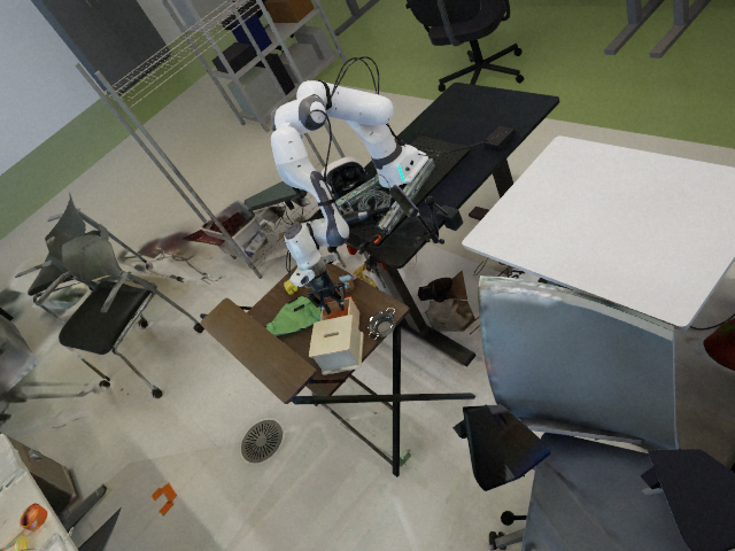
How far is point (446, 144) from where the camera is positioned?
99.48 inches

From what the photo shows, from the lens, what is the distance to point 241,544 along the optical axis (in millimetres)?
2543

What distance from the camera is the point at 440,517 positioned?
228.2 cm

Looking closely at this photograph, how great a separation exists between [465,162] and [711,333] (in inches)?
46.86

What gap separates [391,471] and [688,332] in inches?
52.93

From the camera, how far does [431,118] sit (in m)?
2.728

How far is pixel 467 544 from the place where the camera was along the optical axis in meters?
2.175

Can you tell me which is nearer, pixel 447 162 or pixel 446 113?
pixel 447 162

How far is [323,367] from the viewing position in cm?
203.8

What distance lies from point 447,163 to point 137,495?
7.294 ft

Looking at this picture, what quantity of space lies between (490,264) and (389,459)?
1143 mm

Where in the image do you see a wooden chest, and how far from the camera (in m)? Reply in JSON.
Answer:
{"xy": [337, 357], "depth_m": 1.988}

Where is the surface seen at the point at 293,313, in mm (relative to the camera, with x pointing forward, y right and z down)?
(2312, -291, 151)

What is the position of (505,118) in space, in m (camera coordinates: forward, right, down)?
(2.503, 0.589, -0.667)

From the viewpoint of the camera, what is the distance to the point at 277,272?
3.696 metres

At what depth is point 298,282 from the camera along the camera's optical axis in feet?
6.429

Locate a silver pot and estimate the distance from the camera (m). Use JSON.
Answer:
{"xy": [386, 319], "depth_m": 2.110}

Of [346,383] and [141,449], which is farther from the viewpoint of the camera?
[141,449]
